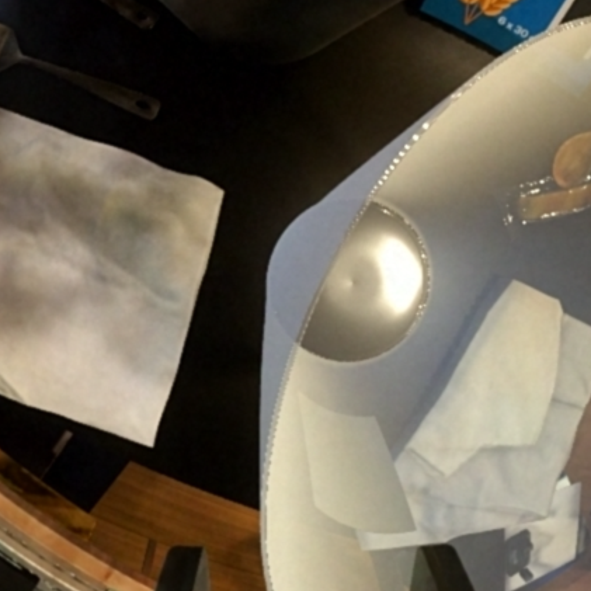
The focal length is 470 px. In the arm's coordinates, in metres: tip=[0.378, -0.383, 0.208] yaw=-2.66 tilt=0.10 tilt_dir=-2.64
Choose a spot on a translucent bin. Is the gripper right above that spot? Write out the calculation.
Translucent bin: pixel (508, 251)
Where the gripper would land: (263, 338)
Gap right in the image ≈ 0.171 m
Gap up in the image ≈ 0.042 m
Image right, in the arm's axes = (cos(yaw), sin(yaw)) = (cos(-2.66), sin(-2.66)) = (-0.886, -0.463)
Image up, in the arm's axes = (-sin(yaw), cos(yaw)) = (0.463, -0.886)
Move = gap right × image right + gap up × image up = 0.171 × (-0.886, -0.463) + 0.042 × (0.463, -0.886) = (-0.132, -0.116) m
New position = tip + move = (0.378, -0.383) + (-0.132, -0.116) = (0.246, -0.499) m
Distance to move = √((-0.132)² + (-0.116)²) = 0.176 m
Lined up (within 0.02 m)? 0.176 ≥ 0.02, so no
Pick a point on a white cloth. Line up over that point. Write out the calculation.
White cloth: pixel (83, 229)
Where the gripper would land: (263, 338)
Gap right in the image ≈ -0.147 m
Gap up in the image ≈ 0.054 m
Image right, in the arm's axes = (cos(yaw), sin(yaw)) = (cos(-2.66), sin(-2.66)) = (-0.886, -0.463)
Image up, in the arm's axes = (-sin(yaw), cos(yaw)) = (0.463, -0.886)
Move = gap right × image right + gap up × image up = -0.147 × (-0.886, -0.463) + 0.054 × (0.463, -0.886) = (0.155, 0.020) m
New position = tip + move = (0.378, -0.383) + (0.155, 0.020) = (0.533, -0.363) m
Distance to move = √(0.155² + 0.020²) = 0.156 m
Lined up before the move (within 0.02 m)? 0.156 ≥ 0.02, so no
